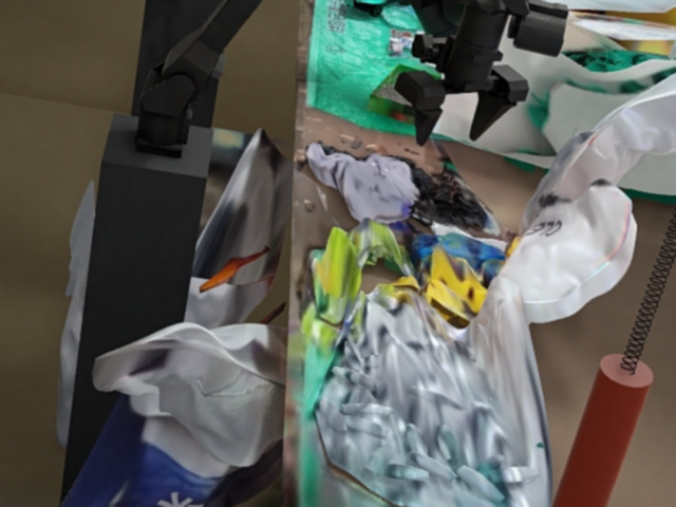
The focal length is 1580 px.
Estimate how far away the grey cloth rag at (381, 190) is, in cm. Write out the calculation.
Real size ≈ 13.9 cm
Edge pixels: (318, 179), (419, 197)
Size in the image = √((419 − 318)² + (197 − 179)²) = 103 px
Distance from the camera = focal length × real size / size in the image = 1580 × 13.9 / 103 = 213.2 cm
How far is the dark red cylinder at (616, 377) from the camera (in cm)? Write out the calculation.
Real size ≈ 4.1 cm
Edge pixels: (596, 371), (649, 389)
Size in the image = √((649 − 596)² + (389 − 371)²) = 56 px
Distance from the camera = focal length × real size / size in the image = 1580 × 4.1 / 56 = 115.7 cm
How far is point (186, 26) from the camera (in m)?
2.64
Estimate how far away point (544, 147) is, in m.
2.20
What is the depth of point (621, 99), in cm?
215.0
